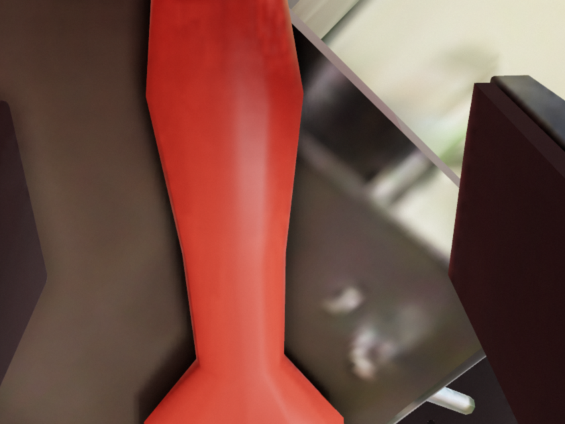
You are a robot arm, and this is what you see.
I'd like to know how much farther point (186, 414) is than point (295, 65) from where the camera is.

Approximately 1.0 in

From the camera's point of view, which is nearer: point (269, 202) or point (4, 103)?

Point (4, 103)

Which of point (524, 81) and point (211, 399) is the camera farther from?

Point (211, 399)

Camera-to-point (282, 205) range?

Approximately 3.5 in

Say how far point (295, 65) is from point (211, 399).

Approximately 2.1 in

